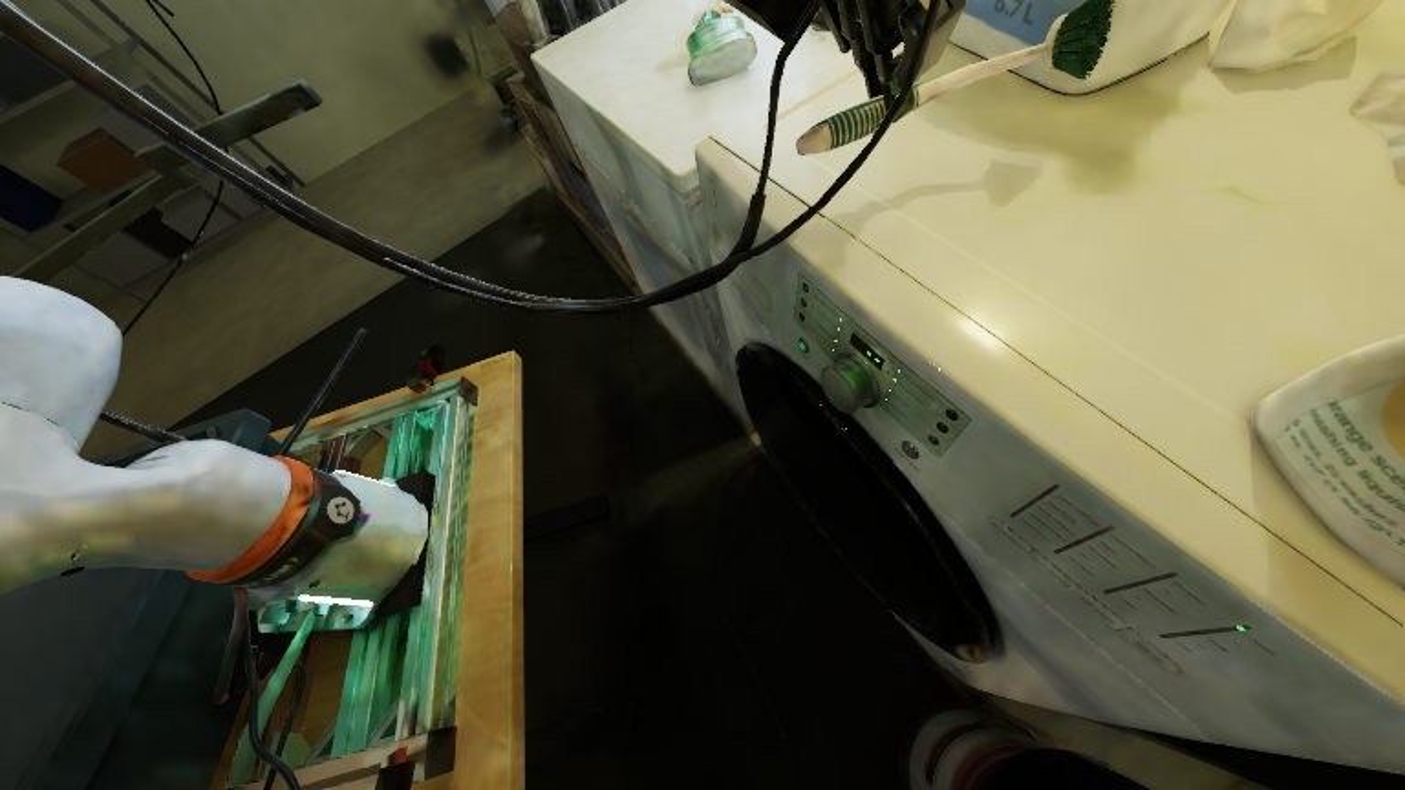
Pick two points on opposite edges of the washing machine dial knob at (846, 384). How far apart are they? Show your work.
Physical size ≈ 4.8 cm
Edge pixels: (835, 362), (859, 409)
Size in pixels = sqrt((859 - 835)^2 + (409 - 362)^2) = 53 px
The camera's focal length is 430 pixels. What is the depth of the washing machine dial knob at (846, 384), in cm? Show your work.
Distance from the camera = focal length * physical size / size in pixels = 430 * 4.8 / 53 = 38.9 cm
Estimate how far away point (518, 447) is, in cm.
67.3
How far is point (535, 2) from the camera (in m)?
1.063
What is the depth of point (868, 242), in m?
0.384
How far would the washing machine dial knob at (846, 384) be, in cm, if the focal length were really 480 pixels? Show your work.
Distance from the camera = focal length * physical size / size in pixels = 480 * 4.8 / 53 = 43.5 cm
